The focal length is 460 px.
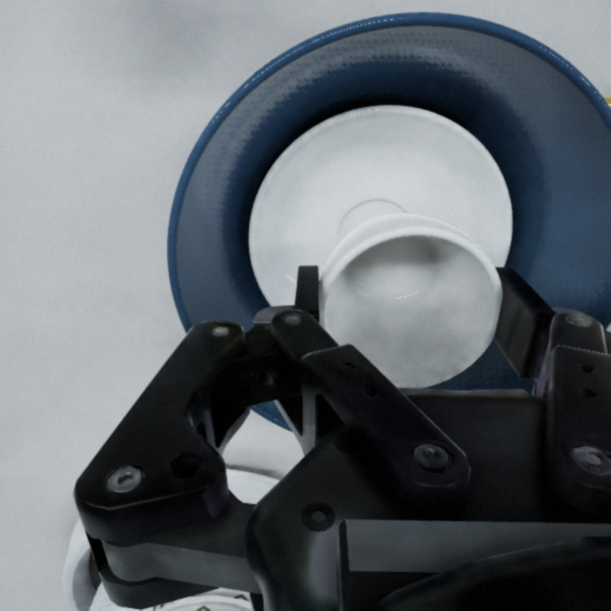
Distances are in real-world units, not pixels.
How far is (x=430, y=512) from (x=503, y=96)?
0.525ft

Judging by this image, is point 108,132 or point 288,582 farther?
point 108,132

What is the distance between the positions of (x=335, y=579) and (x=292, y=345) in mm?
56

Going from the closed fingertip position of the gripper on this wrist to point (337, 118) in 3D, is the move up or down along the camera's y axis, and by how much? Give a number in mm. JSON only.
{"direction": "up", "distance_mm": 69}

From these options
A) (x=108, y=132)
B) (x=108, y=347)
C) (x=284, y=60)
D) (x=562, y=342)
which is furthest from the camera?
(x=108, y=347)

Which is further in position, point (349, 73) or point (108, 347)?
point (108, 347)

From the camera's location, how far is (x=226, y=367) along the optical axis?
0.379 ft

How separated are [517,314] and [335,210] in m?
0.11

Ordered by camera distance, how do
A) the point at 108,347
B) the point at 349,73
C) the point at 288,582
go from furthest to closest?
the point at 108,347
the point at 349,73
the point at 288,582

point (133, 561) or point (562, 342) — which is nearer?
point (133, 561)

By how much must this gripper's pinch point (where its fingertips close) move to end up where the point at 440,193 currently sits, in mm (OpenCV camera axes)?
(28, -45, 44)

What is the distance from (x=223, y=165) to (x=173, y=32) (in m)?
0.07

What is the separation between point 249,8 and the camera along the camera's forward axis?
19.5cm

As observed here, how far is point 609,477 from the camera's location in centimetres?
7.0

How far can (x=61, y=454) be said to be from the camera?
317mm

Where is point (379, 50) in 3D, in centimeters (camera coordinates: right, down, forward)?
(2.5, -8.6, 15.6)

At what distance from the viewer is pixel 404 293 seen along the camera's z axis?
201 mm

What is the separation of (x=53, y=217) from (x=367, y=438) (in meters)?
0.22

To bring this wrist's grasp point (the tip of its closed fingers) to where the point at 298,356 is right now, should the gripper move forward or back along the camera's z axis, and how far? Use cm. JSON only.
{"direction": "back", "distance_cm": 6.4}

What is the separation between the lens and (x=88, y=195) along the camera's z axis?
9.20 inches

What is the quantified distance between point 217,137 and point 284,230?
0.233 feet

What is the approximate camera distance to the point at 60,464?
1.056ft

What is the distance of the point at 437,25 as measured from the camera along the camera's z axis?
139 mm

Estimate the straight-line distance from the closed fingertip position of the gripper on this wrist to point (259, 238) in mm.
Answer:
76

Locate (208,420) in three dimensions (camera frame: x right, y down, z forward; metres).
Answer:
(-0.022, 0.026, 0.103)

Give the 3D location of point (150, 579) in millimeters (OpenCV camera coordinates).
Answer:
(-27, 47, 80)

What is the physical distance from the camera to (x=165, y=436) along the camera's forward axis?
84 mm
